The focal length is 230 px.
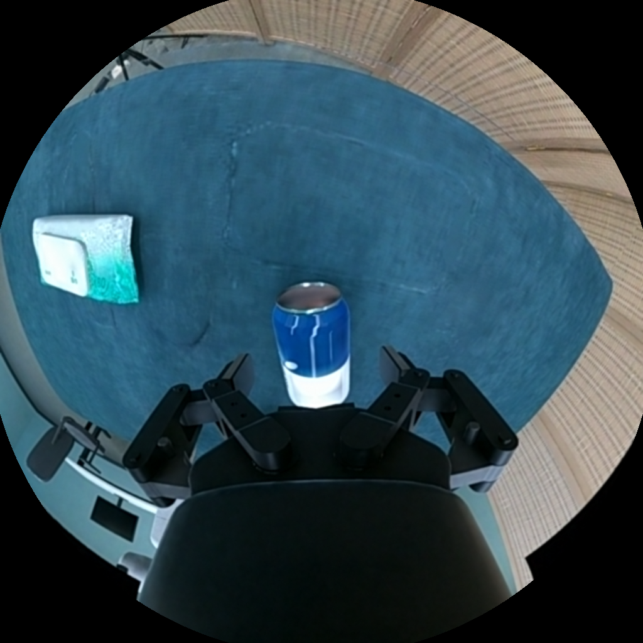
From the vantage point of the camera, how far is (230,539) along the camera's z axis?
0.018m

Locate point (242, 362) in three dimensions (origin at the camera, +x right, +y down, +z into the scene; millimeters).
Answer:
(-47, 24, 129)

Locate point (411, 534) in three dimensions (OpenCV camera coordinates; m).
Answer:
(0.012, 0.027, 0.019)

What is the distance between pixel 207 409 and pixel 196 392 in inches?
0.46

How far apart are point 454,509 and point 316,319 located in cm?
14.3

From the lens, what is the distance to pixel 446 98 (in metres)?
0.432

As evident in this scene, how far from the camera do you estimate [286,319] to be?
0.166m

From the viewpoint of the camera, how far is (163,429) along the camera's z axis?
0.067m

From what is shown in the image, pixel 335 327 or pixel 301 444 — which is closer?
pixel 301 444

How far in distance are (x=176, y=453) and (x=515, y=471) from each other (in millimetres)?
1299

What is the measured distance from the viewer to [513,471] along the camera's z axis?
2.122 ft

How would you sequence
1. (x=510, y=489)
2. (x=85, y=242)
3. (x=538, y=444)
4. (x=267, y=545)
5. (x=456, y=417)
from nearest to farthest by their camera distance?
(x=267, y=545), (x=456, y=417), (x=85, y=242), (x=538, y=444), (x=510, y=489)

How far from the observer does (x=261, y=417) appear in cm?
7.2

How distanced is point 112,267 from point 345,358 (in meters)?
0.239

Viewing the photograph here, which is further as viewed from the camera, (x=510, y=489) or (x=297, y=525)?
(x=510, y=489)

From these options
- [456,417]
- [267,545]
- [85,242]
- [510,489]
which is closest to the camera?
[267,545]

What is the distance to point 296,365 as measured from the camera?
0.594 feet

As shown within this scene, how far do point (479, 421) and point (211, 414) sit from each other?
11.8cm

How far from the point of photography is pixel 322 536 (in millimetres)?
19

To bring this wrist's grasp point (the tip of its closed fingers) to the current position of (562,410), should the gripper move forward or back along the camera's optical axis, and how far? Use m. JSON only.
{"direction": "forward", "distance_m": 0.352}

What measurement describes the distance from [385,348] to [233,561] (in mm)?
135

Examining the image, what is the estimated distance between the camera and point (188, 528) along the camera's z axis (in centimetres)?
2.0

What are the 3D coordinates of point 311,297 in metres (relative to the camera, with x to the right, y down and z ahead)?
(-0.008, -0.019, 0.182)

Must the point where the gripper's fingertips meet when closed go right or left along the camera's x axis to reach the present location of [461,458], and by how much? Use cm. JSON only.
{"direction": "right", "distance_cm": 5.1}

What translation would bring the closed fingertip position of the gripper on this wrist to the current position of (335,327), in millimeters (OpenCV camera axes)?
(14, -22, 13)

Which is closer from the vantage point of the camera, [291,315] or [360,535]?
[360,535]

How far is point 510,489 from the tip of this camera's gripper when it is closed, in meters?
1.277
